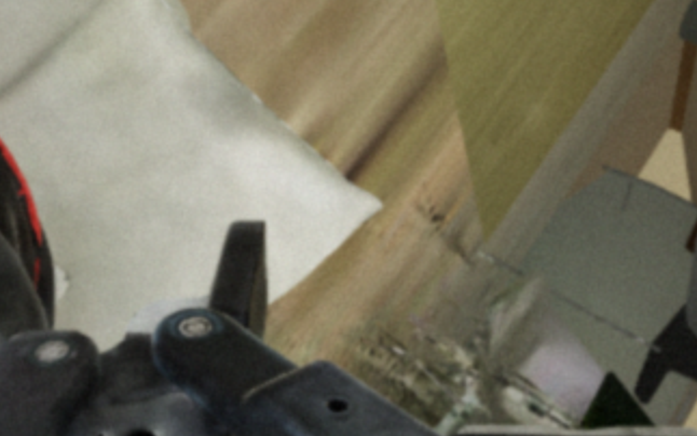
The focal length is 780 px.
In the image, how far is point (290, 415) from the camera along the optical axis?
0.293 ft

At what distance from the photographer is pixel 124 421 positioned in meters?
0.108

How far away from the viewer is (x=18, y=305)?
11.76 inches

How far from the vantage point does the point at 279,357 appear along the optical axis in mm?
106

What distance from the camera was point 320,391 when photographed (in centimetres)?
9.3
